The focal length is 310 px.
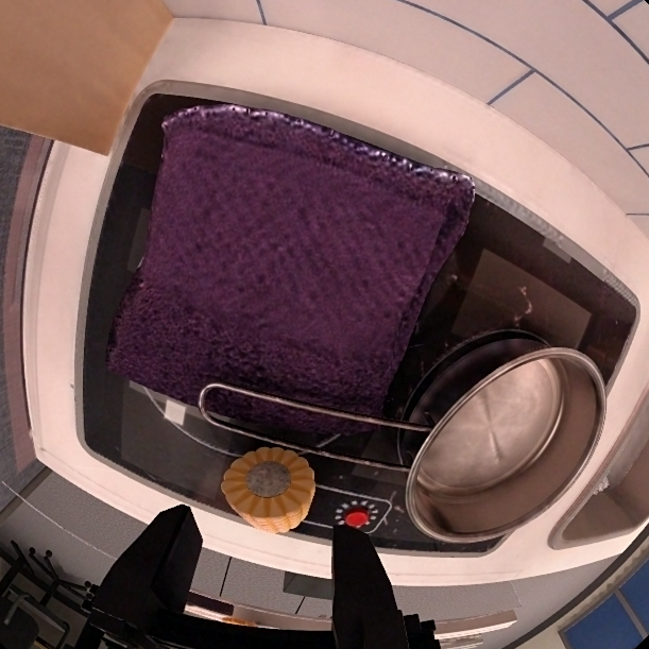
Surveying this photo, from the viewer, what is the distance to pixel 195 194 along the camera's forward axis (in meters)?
0.080

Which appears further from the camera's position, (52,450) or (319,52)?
(52,450)

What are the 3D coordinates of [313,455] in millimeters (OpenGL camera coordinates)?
(-5, -58, -130)

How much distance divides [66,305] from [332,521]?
17.4cm

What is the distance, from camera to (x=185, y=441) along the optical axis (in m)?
0.129

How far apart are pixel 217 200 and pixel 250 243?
1.6 centimetres

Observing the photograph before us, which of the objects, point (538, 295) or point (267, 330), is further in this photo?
point (538, 295)

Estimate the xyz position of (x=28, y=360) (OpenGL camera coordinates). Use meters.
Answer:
(-0.173, -0.022, -0.124)

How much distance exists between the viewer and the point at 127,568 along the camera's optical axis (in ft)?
0.188

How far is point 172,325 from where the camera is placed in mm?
89

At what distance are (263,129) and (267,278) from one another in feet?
0.143

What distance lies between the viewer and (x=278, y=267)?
9.1 centimetres

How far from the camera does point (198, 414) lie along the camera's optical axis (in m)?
0.125

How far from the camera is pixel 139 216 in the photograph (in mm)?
103

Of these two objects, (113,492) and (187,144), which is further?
(113,492)

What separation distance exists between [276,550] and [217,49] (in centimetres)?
26.2

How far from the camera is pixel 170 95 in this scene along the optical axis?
9.1 centimetres

